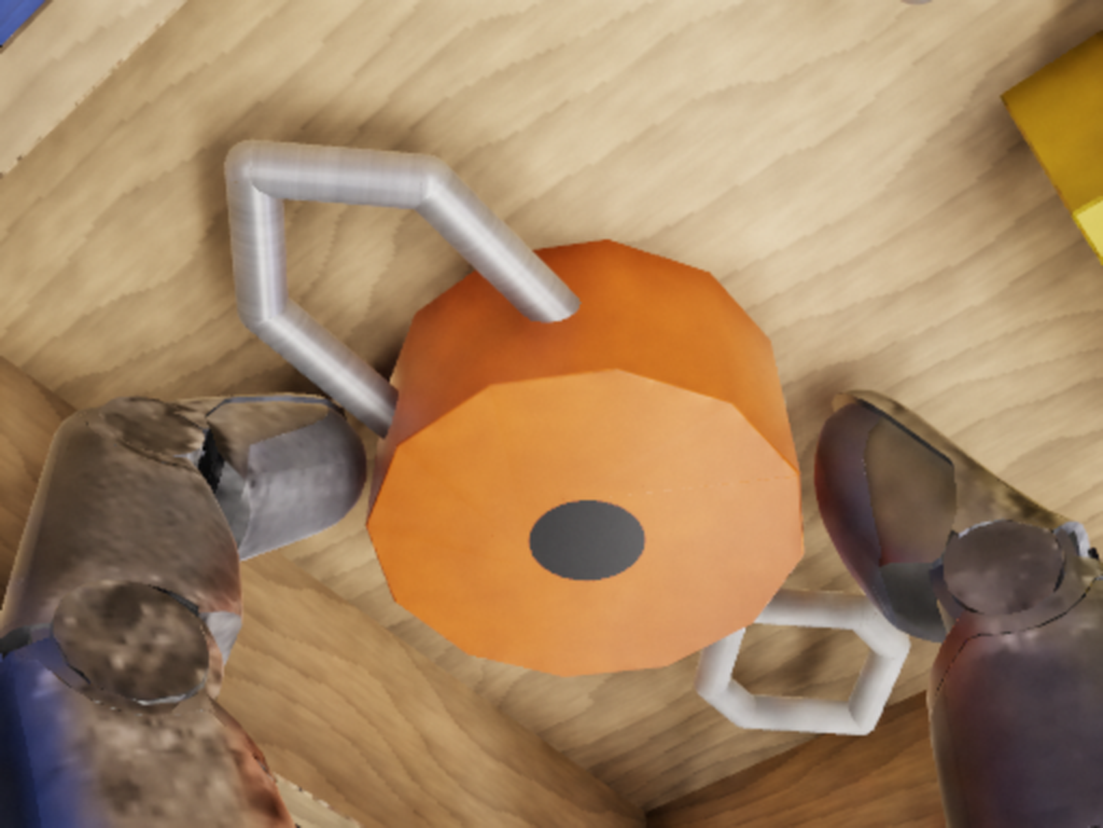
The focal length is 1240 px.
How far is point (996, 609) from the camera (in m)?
0.111
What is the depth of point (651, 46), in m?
0.116
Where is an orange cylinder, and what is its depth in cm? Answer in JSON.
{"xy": [520, 512], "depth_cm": 12.5}
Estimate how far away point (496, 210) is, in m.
0.127
